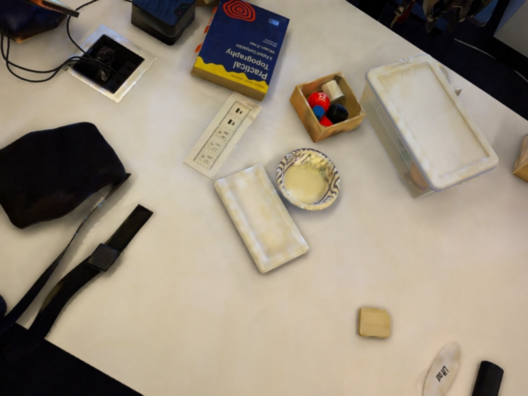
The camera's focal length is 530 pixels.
Query: How long is the white rectangular slab located at (245, 205) from one end to the other?
(A) 2 centimeters
(B) 5 centimeters
(C) 23 centimeters
(D) 10 centimeters
Result: (C)
Query: Would a ruler show the blue patterned bowl located at (304, 180) as wider than 30 centimeters?
(A) No
(B) Yes
Result: (A)
Query: Please work out how wide the white rectangular slab located at (245, 205) is.
(A) 17 centimeters
(B) 33 centimeters
(C) 24 centimeters
(D) 12 centimeters
Result: (D)
